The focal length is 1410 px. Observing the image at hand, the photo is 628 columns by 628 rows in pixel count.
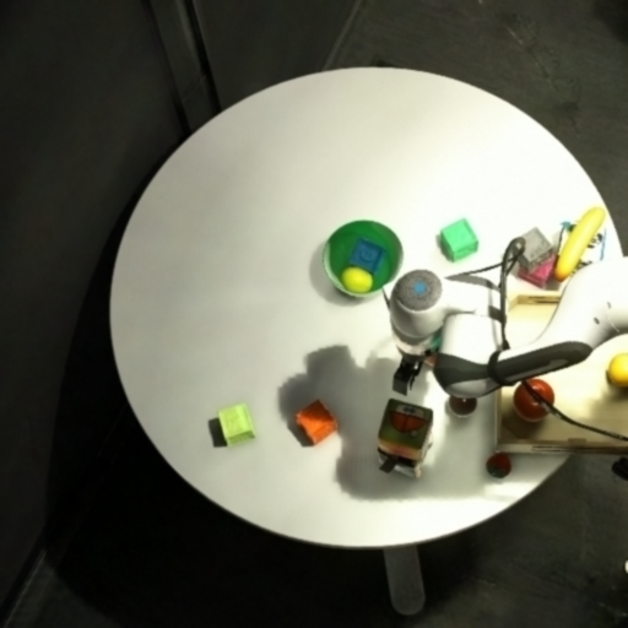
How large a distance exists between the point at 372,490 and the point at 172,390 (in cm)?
42.6

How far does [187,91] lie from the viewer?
293.5cm

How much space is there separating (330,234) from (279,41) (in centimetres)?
73.6

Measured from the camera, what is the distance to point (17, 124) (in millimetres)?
2356

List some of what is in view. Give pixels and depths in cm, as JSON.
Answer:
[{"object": "green block", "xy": [454, 236], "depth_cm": 269.3}, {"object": "yellow banana", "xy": [574, 242], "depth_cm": 260.2}, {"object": "orange block", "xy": [324, 423], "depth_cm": 257.0}]

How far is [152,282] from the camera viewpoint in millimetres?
2759

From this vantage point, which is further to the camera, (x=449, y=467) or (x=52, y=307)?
(x=52, y=307)

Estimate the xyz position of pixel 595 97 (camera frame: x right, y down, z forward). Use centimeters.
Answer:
(73.6, -56.6, 367.9)

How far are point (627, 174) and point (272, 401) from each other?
138.6 centimetres

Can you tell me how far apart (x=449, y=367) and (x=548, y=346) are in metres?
0.165

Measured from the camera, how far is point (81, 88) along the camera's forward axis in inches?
99.49

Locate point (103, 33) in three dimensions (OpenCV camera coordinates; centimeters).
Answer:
(-37.7, -50.2, 252.3)

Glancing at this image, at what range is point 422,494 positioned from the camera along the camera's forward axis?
8.399ft

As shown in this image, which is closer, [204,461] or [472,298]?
[472,298]

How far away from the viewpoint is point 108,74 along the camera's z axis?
102.66 inches

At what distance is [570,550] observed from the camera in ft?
10.625

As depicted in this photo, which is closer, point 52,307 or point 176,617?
point 52,307

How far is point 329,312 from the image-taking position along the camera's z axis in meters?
2.708
